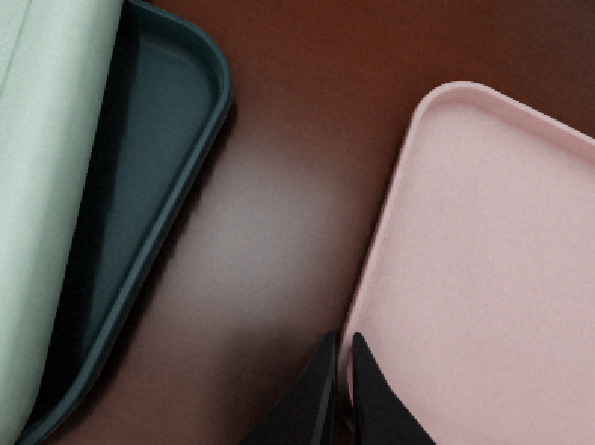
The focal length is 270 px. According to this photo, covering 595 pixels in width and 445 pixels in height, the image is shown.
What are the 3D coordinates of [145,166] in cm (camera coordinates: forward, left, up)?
(11.6, 6.0, 2.3)

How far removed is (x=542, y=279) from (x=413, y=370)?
0.080 meters

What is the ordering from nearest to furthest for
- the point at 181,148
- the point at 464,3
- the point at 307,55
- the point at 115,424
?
1. the point at 115,424
2. the point at 181,148
3. the point at 307,55
4. the point at 464,3

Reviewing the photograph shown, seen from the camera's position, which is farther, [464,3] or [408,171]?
[464,3]

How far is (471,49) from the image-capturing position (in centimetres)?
16.0

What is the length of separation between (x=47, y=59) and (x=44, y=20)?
15mm

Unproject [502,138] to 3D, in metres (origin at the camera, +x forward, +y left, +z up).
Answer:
(0.133, -0.112, 0.046)

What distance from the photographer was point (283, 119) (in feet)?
0.432

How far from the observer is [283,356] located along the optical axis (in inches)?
4.20

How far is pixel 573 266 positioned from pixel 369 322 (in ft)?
0.366

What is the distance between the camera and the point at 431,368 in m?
0.107

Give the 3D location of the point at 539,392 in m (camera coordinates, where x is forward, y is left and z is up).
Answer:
(0.108, -0.107, -0.075)

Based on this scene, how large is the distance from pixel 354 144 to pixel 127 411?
13.8cm

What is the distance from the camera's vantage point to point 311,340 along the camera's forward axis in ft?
0.358

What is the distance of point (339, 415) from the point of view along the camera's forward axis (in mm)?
104

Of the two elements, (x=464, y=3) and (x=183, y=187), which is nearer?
(x=183, y=187)

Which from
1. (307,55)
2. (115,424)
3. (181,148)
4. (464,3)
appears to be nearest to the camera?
(115,424)

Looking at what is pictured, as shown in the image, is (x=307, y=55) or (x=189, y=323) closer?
(x=189, y=323)

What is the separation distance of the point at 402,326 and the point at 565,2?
0.941ft

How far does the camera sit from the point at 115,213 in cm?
11.1

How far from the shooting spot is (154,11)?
119mm

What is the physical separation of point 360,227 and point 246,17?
0.126 m

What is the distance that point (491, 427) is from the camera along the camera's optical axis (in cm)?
10.4
